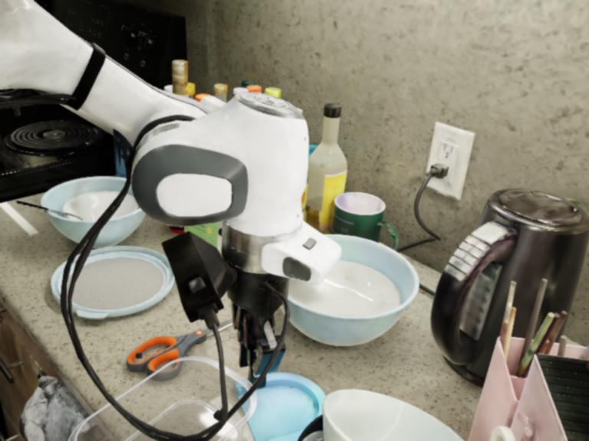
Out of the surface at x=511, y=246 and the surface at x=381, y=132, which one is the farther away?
the surface at x=381, y=132
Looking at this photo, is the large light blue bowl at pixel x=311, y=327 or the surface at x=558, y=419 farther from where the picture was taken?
the large light blue bowl at pixel x=311, y=327
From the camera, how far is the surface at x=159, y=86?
around 130.4 centimeters
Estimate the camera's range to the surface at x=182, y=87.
around 111.2 centimeters
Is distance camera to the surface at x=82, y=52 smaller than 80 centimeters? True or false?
true
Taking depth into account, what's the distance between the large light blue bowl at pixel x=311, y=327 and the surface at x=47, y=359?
around 36.4 centimeters
